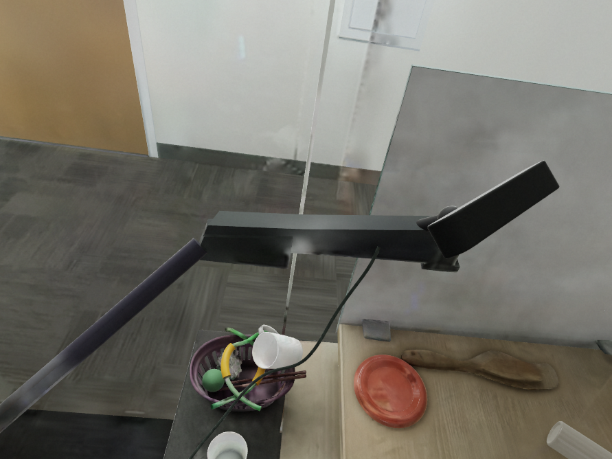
Does the camera see the brown wooden utensil at 513,373 at a greater distance than pixel 403,436? Yes
Say the depth of the red plate at 383,388. In millimeters, please. 784 mm
Guess how far the white cup at 270,348 is from the lens. In millimeters, please. 892 mm
how far away is pixel 498,457 from the camera in this shot
In millimeters, please. 714 mm
Which is farther away in this picture, pixel 62,423 or pixel 565,141? Pixel 62,423
600 mm: is pixel 511,186 farther than that from the camera? No
